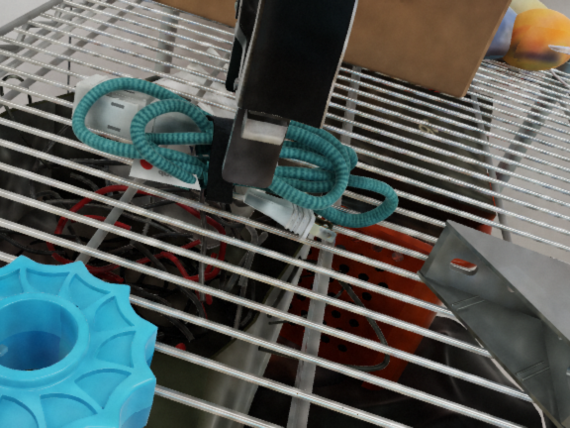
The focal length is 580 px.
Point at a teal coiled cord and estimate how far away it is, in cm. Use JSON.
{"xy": [128, 106], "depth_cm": 29.7}
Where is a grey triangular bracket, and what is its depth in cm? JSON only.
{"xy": [566, 334], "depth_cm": 24.8}
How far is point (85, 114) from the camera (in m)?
0.29
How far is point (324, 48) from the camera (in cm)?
19.2
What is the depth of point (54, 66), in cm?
40.7
